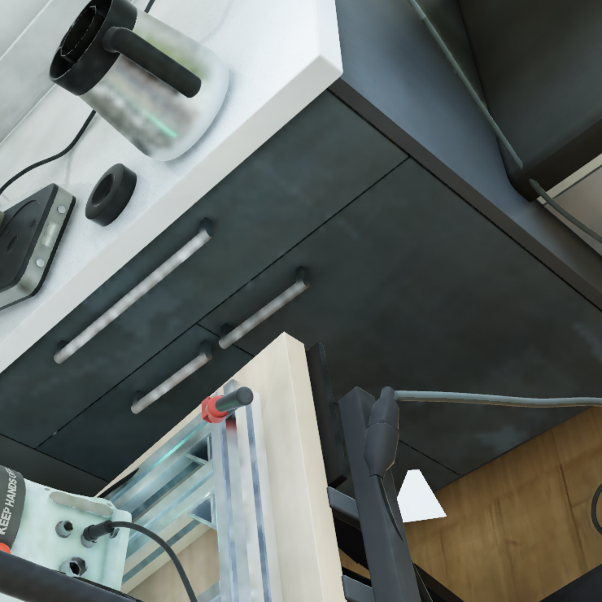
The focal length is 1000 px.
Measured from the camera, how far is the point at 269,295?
140.3 centimetres

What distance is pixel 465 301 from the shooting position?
142.9 cm

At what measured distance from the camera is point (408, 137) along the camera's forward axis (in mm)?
1209

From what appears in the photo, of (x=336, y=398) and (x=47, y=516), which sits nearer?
(x=47, y=516)

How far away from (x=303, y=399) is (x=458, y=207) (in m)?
0.396

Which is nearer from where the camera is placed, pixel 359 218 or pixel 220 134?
pixel 220 134

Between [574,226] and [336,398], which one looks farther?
[336,398]

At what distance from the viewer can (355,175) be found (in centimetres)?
125.0

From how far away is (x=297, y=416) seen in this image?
1011 mm

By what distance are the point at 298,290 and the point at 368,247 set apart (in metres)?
0.112

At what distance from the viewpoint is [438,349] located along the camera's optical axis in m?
1.504

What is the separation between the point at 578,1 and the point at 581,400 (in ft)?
1.942

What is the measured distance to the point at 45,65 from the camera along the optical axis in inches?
71.94

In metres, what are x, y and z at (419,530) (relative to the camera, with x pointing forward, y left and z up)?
(1.926, -0.229, -0.442)

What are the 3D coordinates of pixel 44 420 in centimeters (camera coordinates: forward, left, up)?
(159.2, 41.0, -19.2)

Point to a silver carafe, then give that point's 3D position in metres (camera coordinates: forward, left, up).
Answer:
(128, 77), at (1.165, 0.201, 0.261)

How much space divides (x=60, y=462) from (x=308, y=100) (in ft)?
2.769

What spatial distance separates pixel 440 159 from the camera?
1.240m
